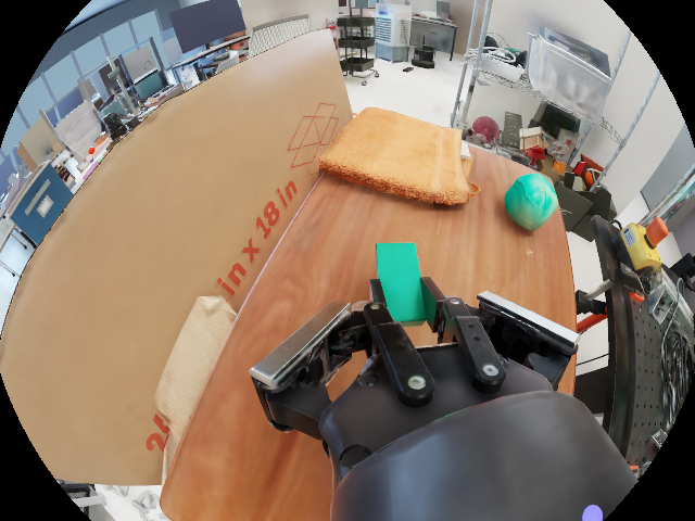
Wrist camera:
camera-to-point (567,287) distance	21.4 cm
camera-to-yellow emergency stop box near (626,242) distance	22.8 cm
camera-to-green ball near (530,190) distance	21.4 cm
